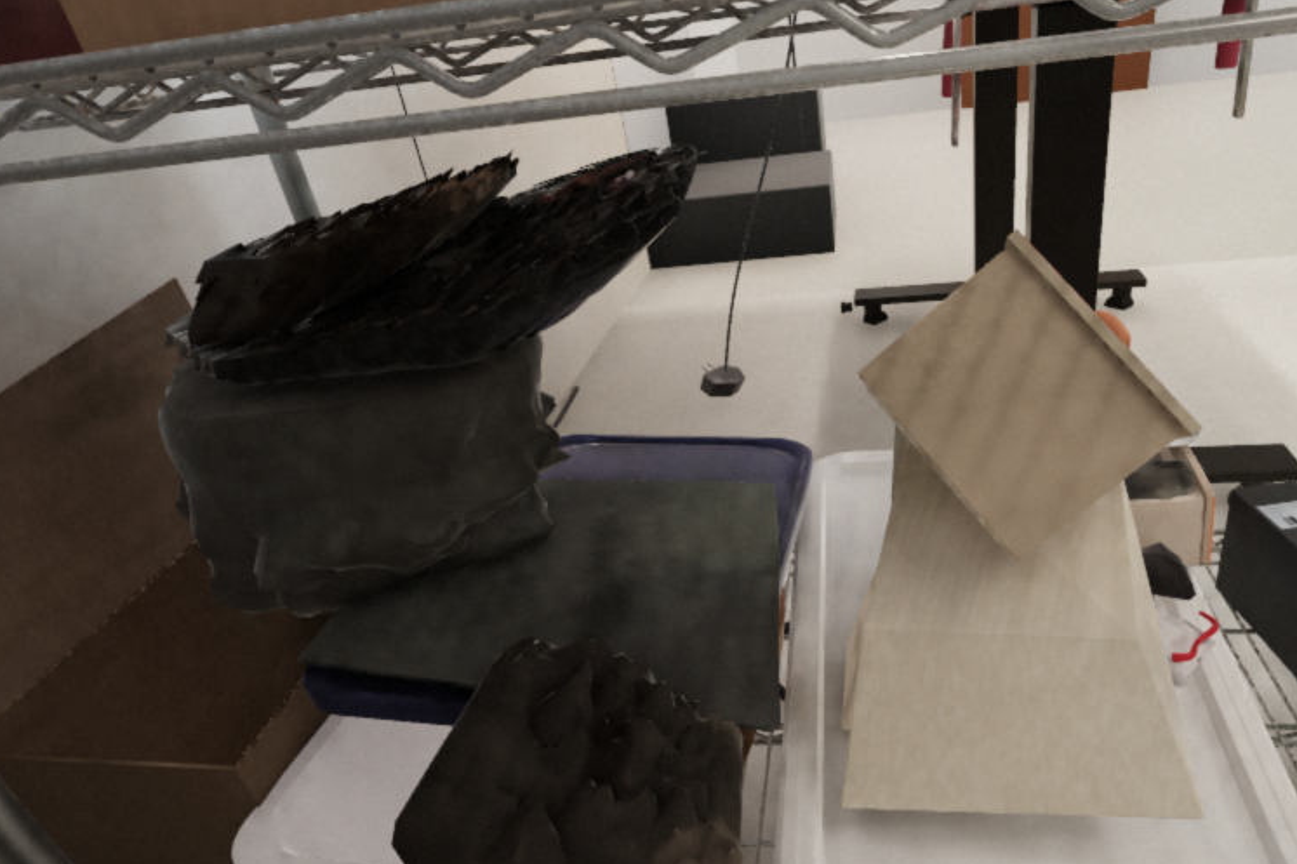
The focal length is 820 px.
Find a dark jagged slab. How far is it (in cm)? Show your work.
Pixel: (411, 219)
Endpoints: (339, 210), (367, 288)
Apparent size = √((367 - 339)² + (288 - 210)²) = 83 px
True size ≈ 5.5 cm
Depth = focal length × true size / apparent size = 820 × 5.5 / 83 = 54.3 cm
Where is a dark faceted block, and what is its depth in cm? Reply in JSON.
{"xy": [538, 817], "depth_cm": 36.2}
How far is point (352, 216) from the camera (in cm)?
57.1
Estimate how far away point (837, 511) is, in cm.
72.4
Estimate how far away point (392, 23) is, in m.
0.229
